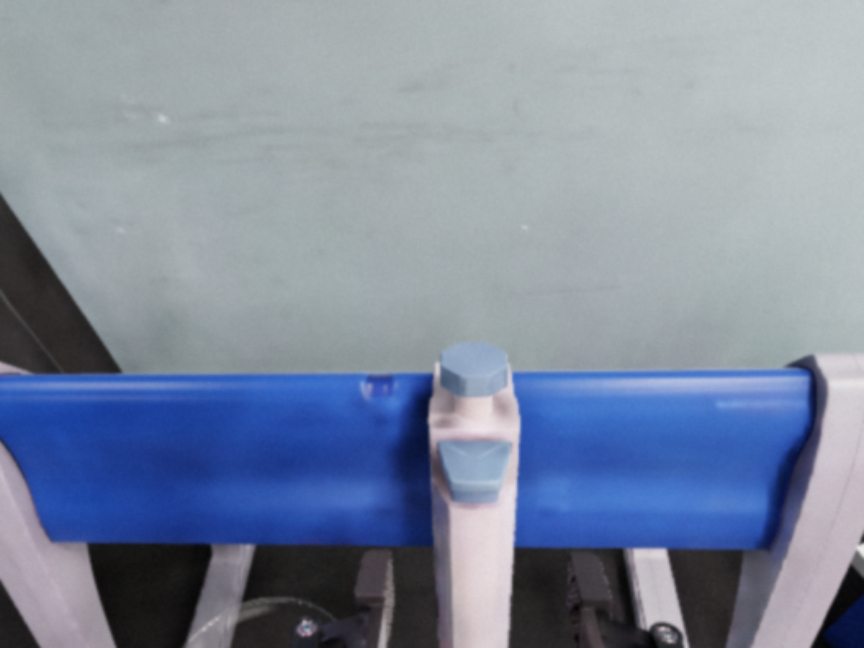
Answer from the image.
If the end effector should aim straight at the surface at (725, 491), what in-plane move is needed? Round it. right by 0.08 m and up by 0.01 m
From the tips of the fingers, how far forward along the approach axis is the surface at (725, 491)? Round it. 0.04 m
